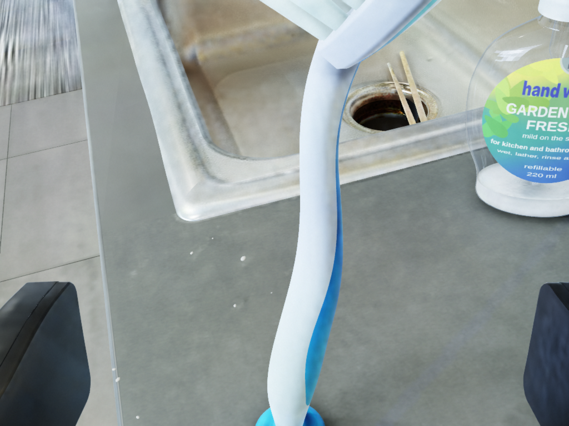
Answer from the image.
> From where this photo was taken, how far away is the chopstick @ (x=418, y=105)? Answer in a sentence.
The depth is 689 millimeters.
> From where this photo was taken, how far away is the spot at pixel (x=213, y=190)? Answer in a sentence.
The depth is 395 millimeters.
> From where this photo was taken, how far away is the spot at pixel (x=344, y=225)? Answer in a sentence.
The depth is 366 millimeters.
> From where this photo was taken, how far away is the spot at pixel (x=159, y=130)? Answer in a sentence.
The depth is 463 millimeters.
